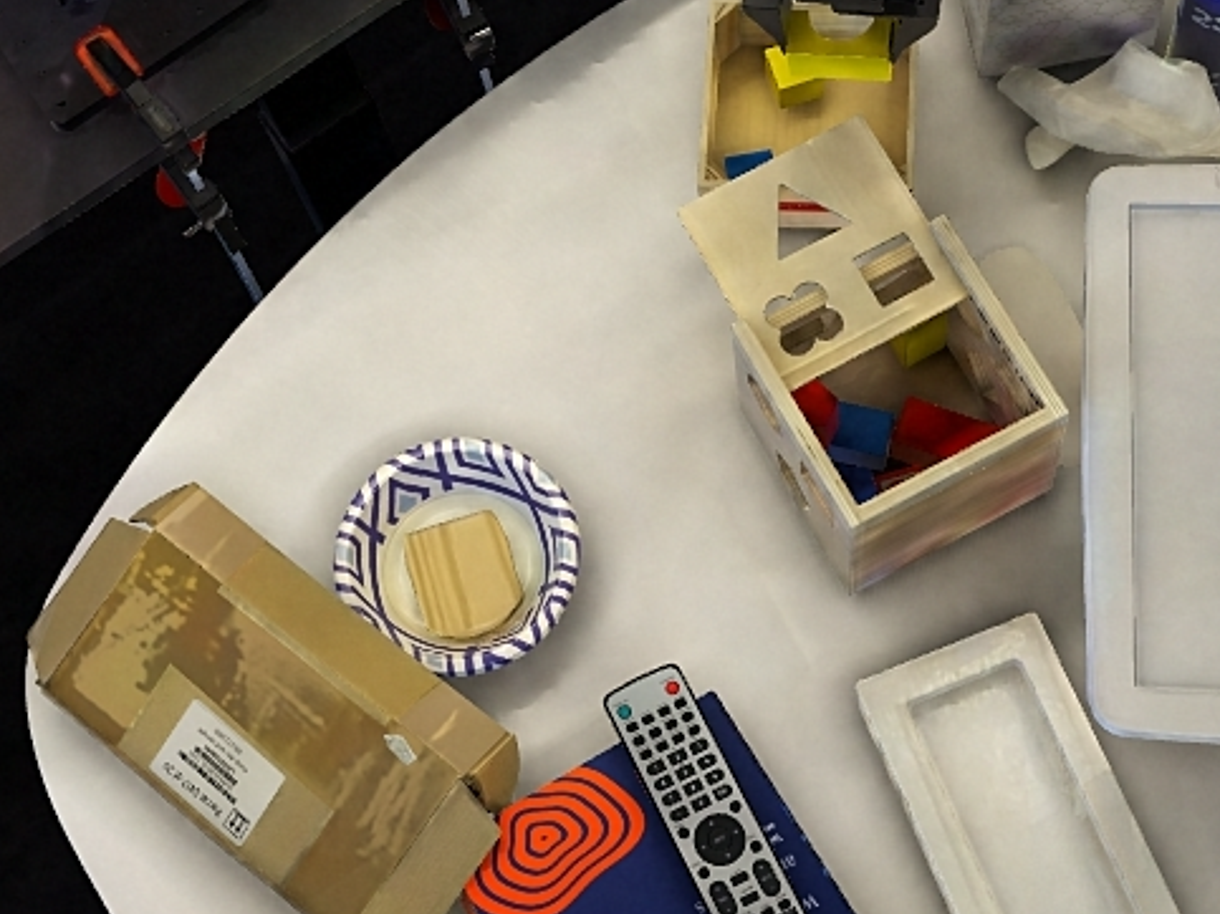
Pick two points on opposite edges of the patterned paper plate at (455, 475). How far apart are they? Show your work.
Real span ≈ 14.8 cm
Opposite edges: (371, 477), (555, 623)
Apparent span = sqrt((555 - 371)^2 + (623 - 477)^2) = 235 px
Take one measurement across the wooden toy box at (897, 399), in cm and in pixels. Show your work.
Real span ≈ 25.1 cm
Opposite edges: (761, 164), (974, 530)
Apparent span = sqrt((974 - 761)^2 + (530 - 164)^2) = 423 px
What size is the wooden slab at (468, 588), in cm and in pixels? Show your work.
Real span ≈ 7.6 cm
Opposite edges: (446, 523), (484, 636)
Apparent span = sqrt((484 - 446)^2 + (636 - 523)^2) = 119 px
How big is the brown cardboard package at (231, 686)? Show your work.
Real span ≈ 30.9 cm
Opposite edges: (78, 565), (472, 876)
Apparent span = sqrt((472 - 78)^2 + (876 - 565)^2) = 502 px
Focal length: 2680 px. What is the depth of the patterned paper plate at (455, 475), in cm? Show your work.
Distance from the camera = focal length * real span / apparent span = 2680 * 14.8 / 235 = 168.8 cm
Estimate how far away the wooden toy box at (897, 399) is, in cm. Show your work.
Distance from the camera = focal length * real span / apparent span = 2680 * 25.1 / 423 = 159.0 cm
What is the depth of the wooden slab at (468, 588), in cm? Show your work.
Distance from the camera = focal length * real span / apparent span = 2680 * 7.6 / 119 = 171.2 cm
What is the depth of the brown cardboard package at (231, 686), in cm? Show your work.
Distance from the camera = focal length * real span / apparent span = 2680 * 30.9 / 502 = 165.0 cm
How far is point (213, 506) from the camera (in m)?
1.627
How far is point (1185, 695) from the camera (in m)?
1.448
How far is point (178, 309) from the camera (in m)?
2.572
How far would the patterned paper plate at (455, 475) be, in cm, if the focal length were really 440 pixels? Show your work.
Distance from the camera = focal length * real span / apparent span = 440 * 14.8 / 235 = 27.7 cm
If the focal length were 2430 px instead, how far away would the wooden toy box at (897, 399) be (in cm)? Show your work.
Distance from the camera = focal length * real span / apparent span = 2430 * 25.1 / 423 = 144.2 cm
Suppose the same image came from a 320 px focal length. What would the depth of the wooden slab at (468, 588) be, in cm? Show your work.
Distance from the camera = focal length * real span / apparent span = 320 * 7.6 / 119 = 20.4 cm
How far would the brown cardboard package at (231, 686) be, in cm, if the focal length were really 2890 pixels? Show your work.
Distance from the camera = focal length * real span / apparent span = 2890 * 30.9 / 502 = 177.9 cm
